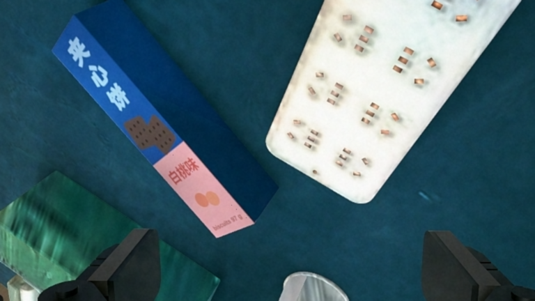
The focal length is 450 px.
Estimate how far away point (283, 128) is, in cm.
32.7
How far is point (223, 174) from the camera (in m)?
0.363
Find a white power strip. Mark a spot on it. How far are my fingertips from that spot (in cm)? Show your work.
Where the fingertips would meet: pixel (289, 249), depth ≈ 15.0 cm
White power strip: pixel (397, 88), depth ≈ 27.2 cm
Ahead = object depth − fingertip depth = 27.2 − 15.0 = 12.2 cm
Right of the fingertips ≈ 7.2 cm
Down from the fingertips ≈ -7.1 cm
Straight-line distance = √(ahead² + right² + down²) = √(12.2² + 7.2² + (-7.1)²) = 15.8 cm
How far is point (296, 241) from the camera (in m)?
0.433
